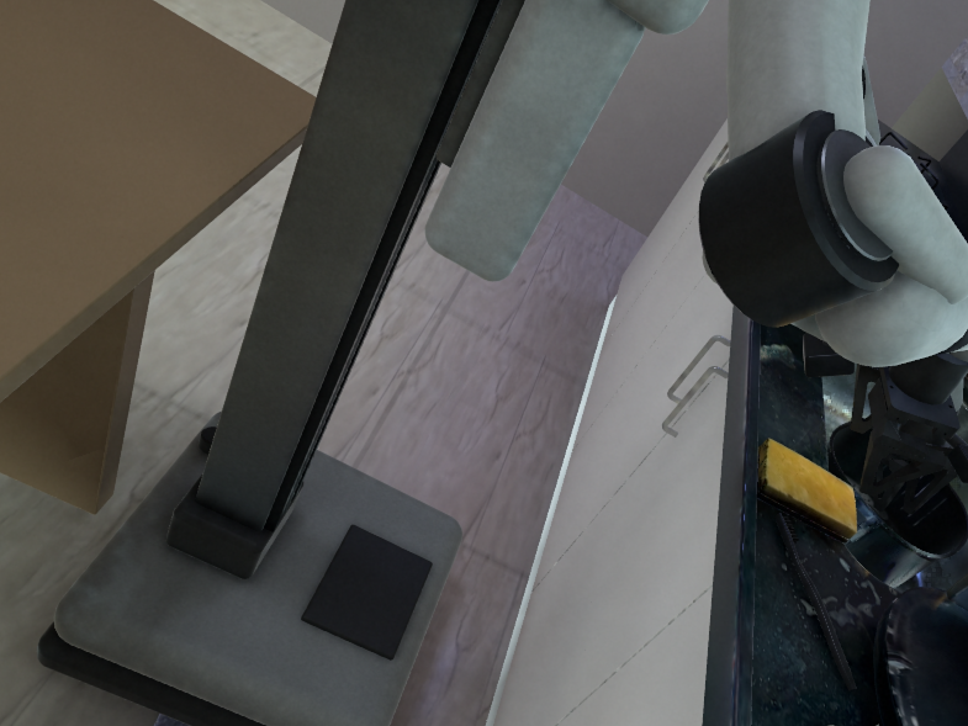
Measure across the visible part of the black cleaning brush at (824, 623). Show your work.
Actual span ≈ 17.9 cm
Edges: (780, 512), (851, 691)
Span in the image = √((851 − 780)² + (691 − 512)²) = 193 px
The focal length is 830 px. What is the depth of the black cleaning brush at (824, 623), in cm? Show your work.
Depth = focal length × actual span ÷ span in the image = 830 × 17.9 ÷ 193 = 77.0 cm
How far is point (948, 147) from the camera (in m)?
2.161
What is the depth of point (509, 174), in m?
0.734
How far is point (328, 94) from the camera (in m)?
0.747
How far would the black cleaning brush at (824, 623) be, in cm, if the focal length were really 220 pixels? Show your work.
Depth = focal length × actual span ÷ span in the image = 220 × 17.9 ÷ 193 = 20.4 cm
